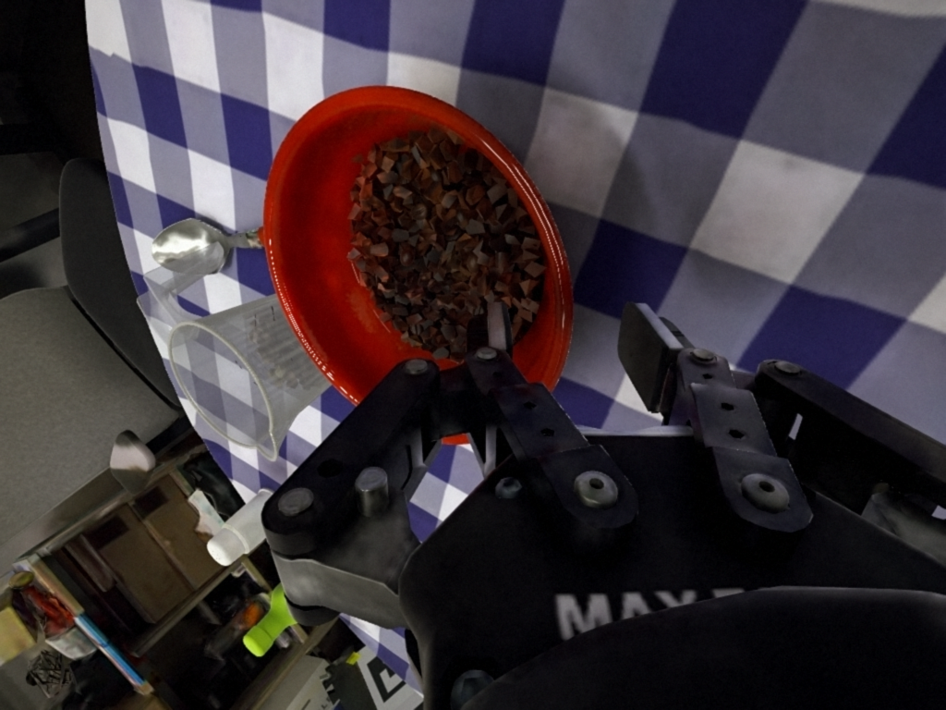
Query: Sighting down the gripper, is the dark brown chunks near (498, 204) within 1 in of that line? (yes/no)
Result: No.
Query: Give me the fingertip distance to the white shaker bottle near (243, 526). (in inches)
Result: 16.6 in.
Query: How long is a straight line from the fingertips to the clear measuring cup near (239, 377) (inches)?
Result: 9.5 in.
